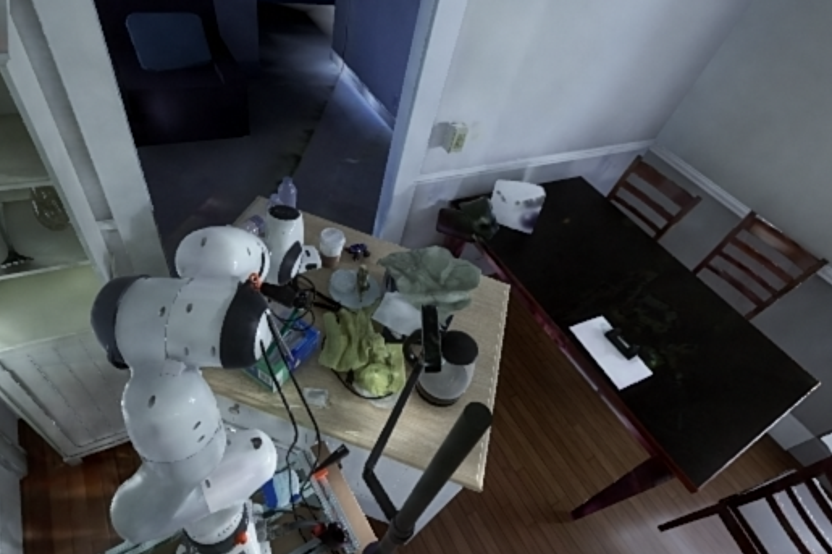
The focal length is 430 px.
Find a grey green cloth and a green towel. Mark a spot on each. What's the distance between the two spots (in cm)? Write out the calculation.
Grey green cloth: at (441, 288), depth ≈ 124.6 cm
Green towel: at (383, 370), depth ≈ 123.7 cm
Gap in the image plane ≈ 29.0 cm
Depth gap = 124.6 − 123.7 = 0.9 cm
Distance = √(gap in the image plane² + depth gap²) = √(29.0² + 0.9²) = 29.0 cm
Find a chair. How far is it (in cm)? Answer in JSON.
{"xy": [800, 541], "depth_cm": 152.4}
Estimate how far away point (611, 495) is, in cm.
177.0
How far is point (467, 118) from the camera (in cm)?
184.7
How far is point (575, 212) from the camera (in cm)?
233.0
